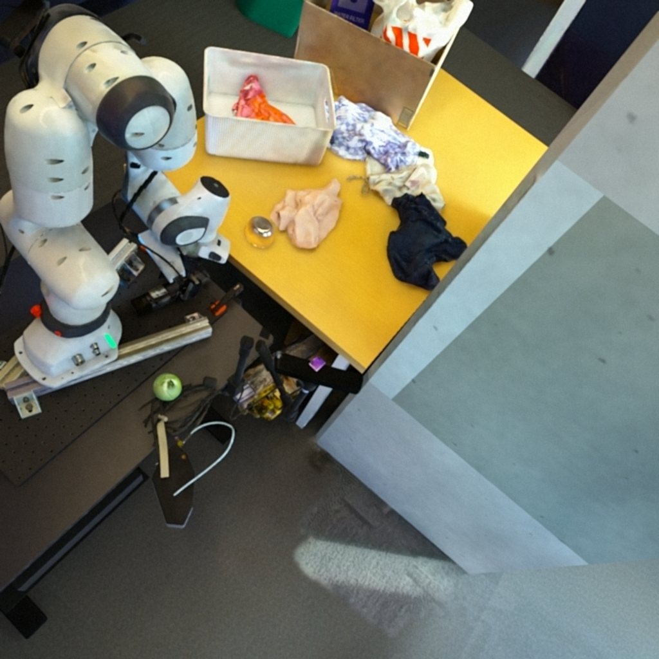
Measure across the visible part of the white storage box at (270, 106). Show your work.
True span ≈ 43.0 cm
Opposite edges: (203, 99), (335, 114)
Span in the image = √((335 - 203)² + (114 - 99)²) = 133 px
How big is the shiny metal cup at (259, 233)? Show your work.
True span ≈ 8.6 cm
Opposite edges: (259, 216), (259, 246)
Span in the image = 246 - 216 = 30 px
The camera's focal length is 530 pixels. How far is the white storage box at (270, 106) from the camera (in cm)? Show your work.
Depth = focal length · true span / span in the image = 530 · 43.0 / 133 = 171.4 cm
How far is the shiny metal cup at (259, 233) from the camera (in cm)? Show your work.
Depth = focal length · true span / span in the image = 530 · 8.6 / 30 = 151.9 cm
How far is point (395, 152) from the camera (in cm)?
177.4
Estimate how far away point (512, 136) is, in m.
2.016
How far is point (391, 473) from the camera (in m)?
1.806
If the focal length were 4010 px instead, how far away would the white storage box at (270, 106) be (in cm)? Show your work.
Depth = focal length · true span / span in the image = 4010 · 43.0 / 133 = 1296.5 cm
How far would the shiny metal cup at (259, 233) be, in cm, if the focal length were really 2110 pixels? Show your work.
Depth = focal length · true span / span in the image = 2110 · 8.6 / 30 = 604.9 cm
